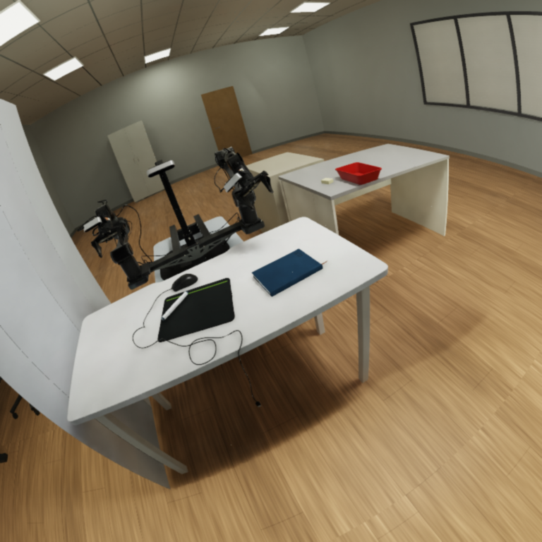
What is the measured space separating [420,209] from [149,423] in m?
2.731

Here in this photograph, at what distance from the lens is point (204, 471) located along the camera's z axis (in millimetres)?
1088

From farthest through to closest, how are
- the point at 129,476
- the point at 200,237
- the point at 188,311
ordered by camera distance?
the point at 200,237
the point at 129,476
the point at 188,311

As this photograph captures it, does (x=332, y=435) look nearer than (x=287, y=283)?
No

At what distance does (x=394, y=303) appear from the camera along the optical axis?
170.5 cm

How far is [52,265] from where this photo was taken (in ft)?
3.527

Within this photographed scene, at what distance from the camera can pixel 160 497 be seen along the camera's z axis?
98.0 centimetres

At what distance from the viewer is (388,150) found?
209.6cm

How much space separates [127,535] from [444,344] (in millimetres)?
2007

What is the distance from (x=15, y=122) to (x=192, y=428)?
2.090 metres

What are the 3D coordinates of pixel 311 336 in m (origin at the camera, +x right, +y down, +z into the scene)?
(0.252, 0.406, 1.677)

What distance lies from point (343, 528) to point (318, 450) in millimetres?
404

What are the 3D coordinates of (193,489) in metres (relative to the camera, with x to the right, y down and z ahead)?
(-0.374, 1.058, 1.011)

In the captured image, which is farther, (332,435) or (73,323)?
(332,435)

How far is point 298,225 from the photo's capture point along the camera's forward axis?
4.187 feet

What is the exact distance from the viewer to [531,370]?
96.9 centimetres

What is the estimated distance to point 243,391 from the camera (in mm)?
1459
